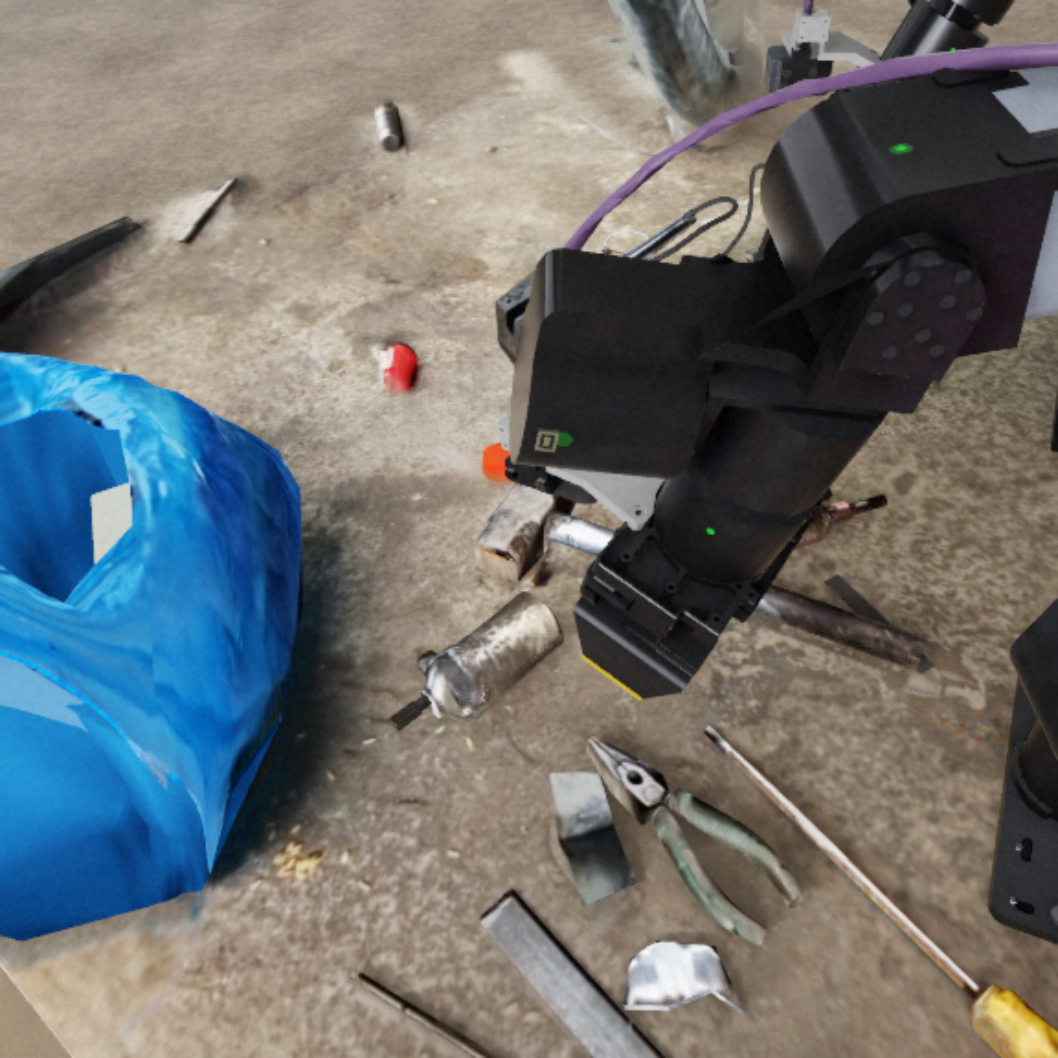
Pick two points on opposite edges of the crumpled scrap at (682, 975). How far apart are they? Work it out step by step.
Actual size ≈ 5.6 cm
Edges: (628, 974), (729, 977)
Apparent size = √((729 − 628)² + (977 − 974)²) = 101 px
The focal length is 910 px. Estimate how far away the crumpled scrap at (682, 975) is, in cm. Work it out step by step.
Depth = focal length × actual size / apparent size = 910 × 5.6 / 101 = 50.5 cm
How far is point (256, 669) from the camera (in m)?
0.580
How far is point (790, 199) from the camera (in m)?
0.272
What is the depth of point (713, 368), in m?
0.297
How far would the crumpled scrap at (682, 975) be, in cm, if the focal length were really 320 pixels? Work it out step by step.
Depth = focal length × actual size / apparent size = 320 × 5.6 / 101 = 17.7 cm
